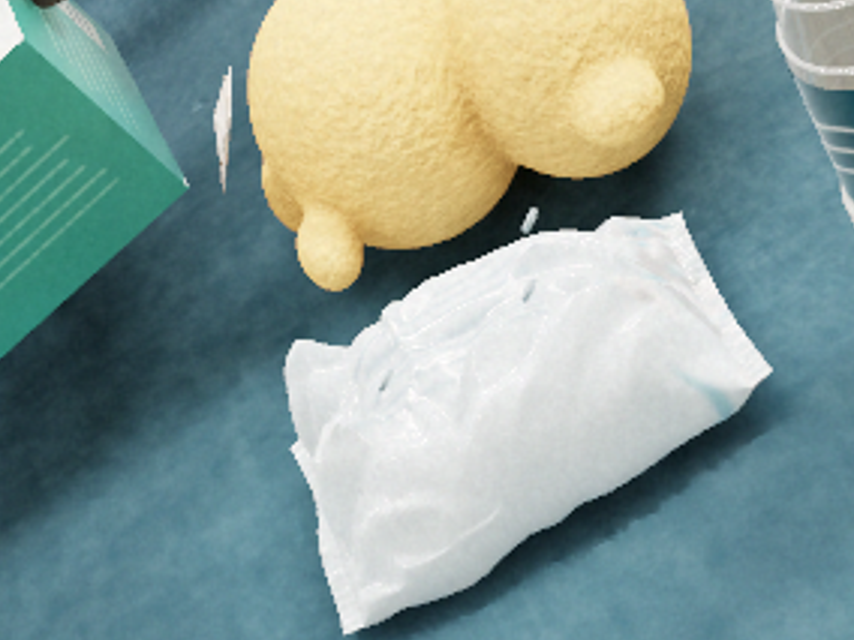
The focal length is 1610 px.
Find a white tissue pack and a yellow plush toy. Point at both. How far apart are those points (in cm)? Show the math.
White tissue pack: at (497, 437), depth: about 55.2 cm
Yellow plush toy: at (476, 70), depth: about 61.9 cm
Difference in the image plane: about 14.5 cm
Depth difference = 61.9 - 55.2 = 6.7 cm
Total distance = sqrt(difference in the image plane^2 + depth difference^2) = sqrt(14.5^2 + 6.7^2) = 16.0 cm
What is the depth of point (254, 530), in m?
0.66
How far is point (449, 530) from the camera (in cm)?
56.8
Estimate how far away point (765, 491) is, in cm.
55.6
